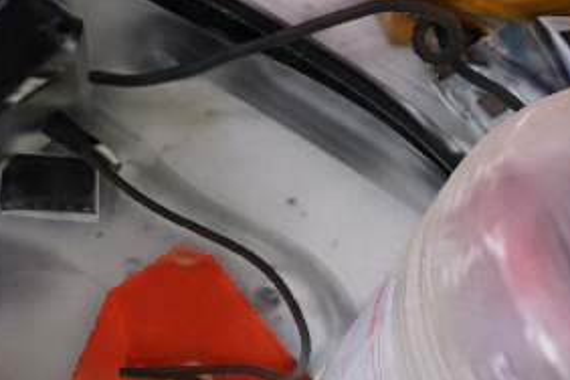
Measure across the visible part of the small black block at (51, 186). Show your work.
True span ≈ 2.5 cm
Opposite edges: (0, 183), (98, 189)
Span in pixels = √((98 - 0)² + (189 - 183)²) = 98 px
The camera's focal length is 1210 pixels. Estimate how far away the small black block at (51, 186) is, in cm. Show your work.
Depth = focal length × true span / span in pixels = 1210 × 2.5 / 98 = 30.9 cm
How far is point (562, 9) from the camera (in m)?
0.361
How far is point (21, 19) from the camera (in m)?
0.310
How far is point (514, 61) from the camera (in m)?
0.352
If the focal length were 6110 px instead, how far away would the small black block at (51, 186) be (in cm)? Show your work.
Depth = focal length × true span / span in pixels = 6110 × 2.5 / 98 = 155.9 cm
